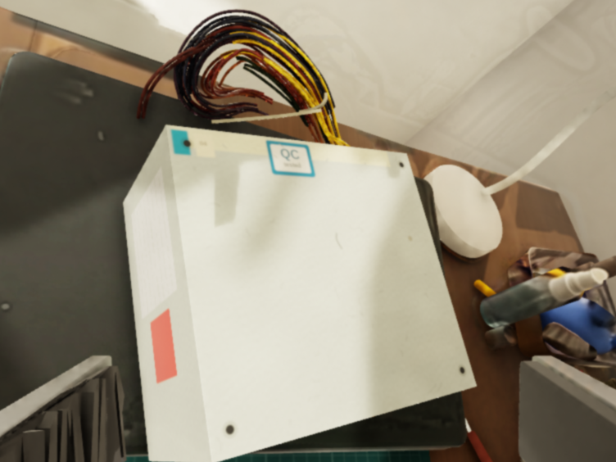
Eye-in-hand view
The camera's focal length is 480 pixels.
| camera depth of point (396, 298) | 25.9 cm |
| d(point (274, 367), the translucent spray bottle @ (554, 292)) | 31.4 cm |
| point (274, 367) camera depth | 20.7 cm |
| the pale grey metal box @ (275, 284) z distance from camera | 22.2 cm |
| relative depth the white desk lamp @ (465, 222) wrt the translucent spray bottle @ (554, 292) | 7.9 cm |
